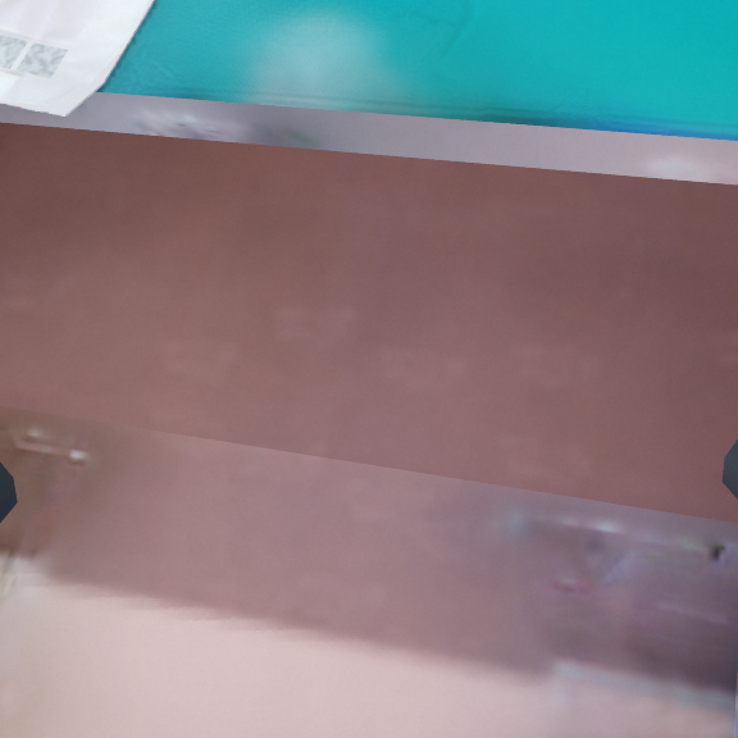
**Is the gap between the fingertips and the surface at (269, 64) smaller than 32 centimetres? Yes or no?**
Yes.

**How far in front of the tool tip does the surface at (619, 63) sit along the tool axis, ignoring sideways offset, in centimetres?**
I'd say 21.4 centimetres.

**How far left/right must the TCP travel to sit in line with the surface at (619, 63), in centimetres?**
Probably 8.8 centimetres to the right.

